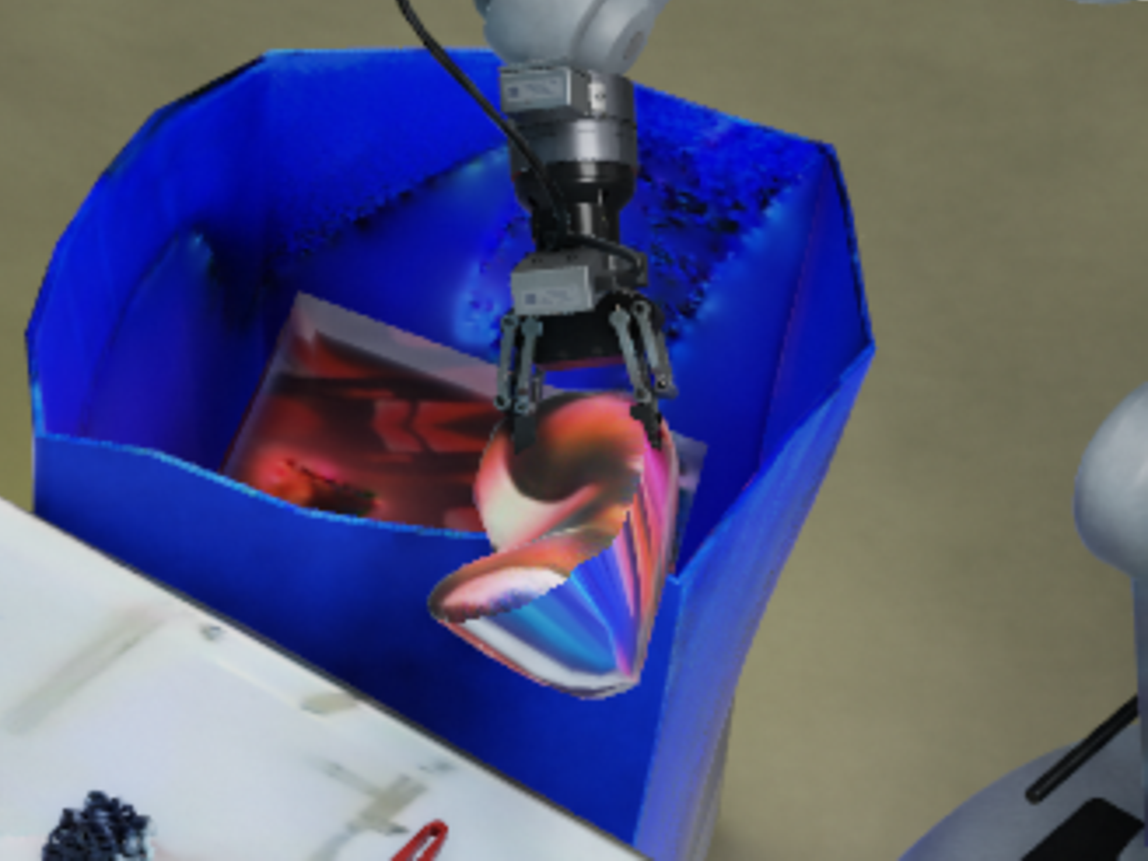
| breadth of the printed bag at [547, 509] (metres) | 0.12 |
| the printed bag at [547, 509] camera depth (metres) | 3.90 |
